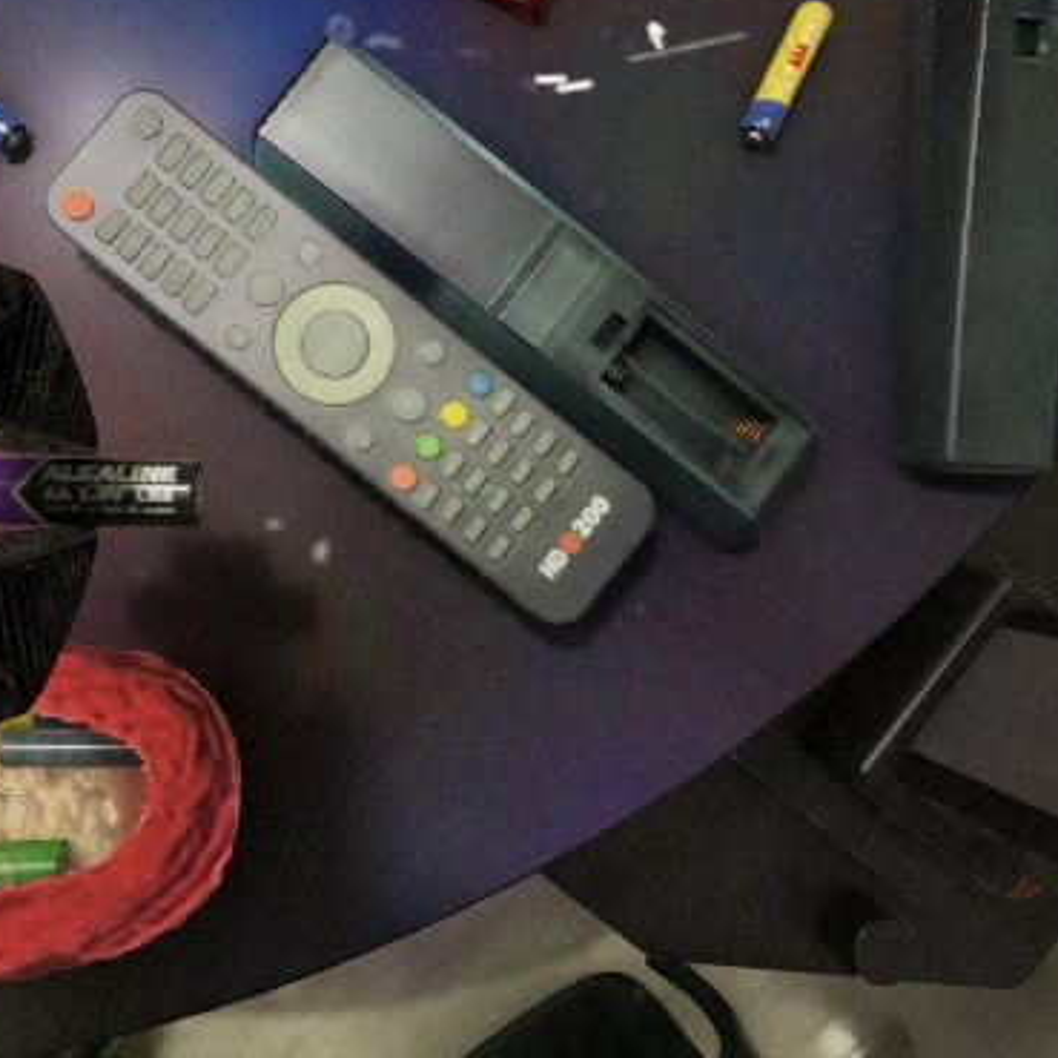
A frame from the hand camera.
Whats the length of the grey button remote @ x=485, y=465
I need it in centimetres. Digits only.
18.8

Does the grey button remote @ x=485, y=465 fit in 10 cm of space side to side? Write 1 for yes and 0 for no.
1

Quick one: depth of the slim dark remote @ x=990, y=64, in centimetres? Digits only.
26.6

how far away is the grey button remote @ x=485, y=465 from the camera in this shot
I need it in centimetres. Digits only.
25.5

